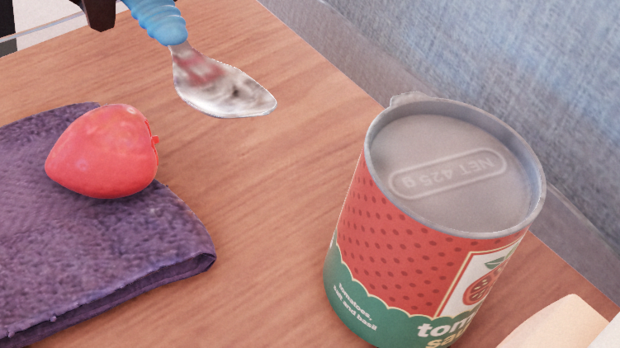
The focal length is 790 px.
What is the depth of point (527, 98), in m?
0.423
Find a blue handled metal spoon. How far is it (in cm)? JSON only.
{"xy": [204, 89], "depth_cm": 28.9}
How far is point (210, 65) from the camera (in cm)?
29.9
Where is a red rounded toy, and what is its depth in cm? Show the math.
Pixel: (117, 162)
Opposite edges: (65, 130), (155, 175)
Size in the image = √((155 − 65)² + (175 − 130)²) = 101 px
Physical size ≈ 4.1 cm
Distance from the camera = focal length × physical size / size in the image = 790 × 4.1 / 101 = 32.1 cm
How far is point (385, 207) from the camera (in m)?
0.273
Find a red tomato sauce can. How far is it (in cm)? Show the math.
Pixel: (423, 153)
Opposite edges: (352, 331), (489, 113)
Size in the image = √((489 − 352)² + (331 − 113)²) = 257 px
Physical size ≈ 10.2 cm
Distance from the camera = focal length × physical size / size in the image = 790 × 10.2 / 257 = 31.4 cm
